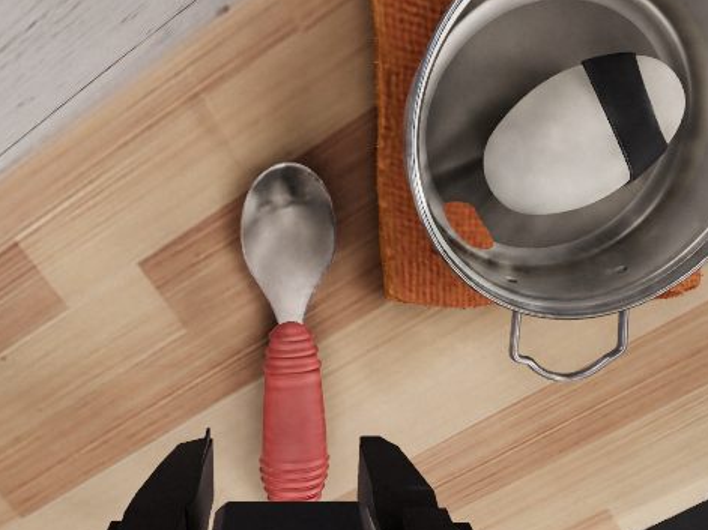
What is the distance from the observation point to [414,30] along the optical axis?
16.9 centimetres

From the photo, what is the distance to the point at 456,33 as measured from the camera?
16.9 cm

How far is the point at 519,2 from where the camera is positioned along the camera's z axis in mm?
170

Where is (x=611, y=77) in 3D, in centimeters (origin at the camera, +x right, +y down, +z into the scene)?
(6.1, -4.5, 14.2)

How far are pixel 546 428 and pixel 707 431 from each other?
0.200 ft

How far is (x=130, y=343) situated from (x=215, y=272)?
0.140 ft

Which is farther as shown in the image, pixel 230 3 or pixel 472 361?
pixel 472 361

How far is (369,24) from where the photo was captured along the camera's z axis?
174 mm

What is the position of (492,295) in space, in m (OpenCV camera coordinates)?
(0.038, 0.009, 0.159)

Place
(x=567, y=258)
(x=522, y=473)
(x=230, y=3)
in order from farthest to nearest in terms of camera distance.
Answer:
(x=522, y=473)
(x=567, y=258)
(x=230, y=3)

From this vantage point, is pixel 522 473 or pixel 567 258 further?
pixel 522 473

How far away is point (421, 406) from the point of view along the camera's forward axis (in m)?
0.207

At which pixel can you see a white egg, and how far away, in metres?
(582,113), 0.141 metres

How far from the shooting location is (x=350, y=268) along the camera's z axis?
0.192 meters

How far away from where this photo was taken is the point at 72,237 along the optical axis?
178mm

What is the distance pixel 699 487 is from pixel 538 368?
11.3cm

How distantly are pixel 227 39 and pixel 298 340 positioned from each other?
0.101 meters

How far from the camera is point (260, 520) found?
8.9 centimetres

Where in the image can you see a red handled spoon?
(292, 431)
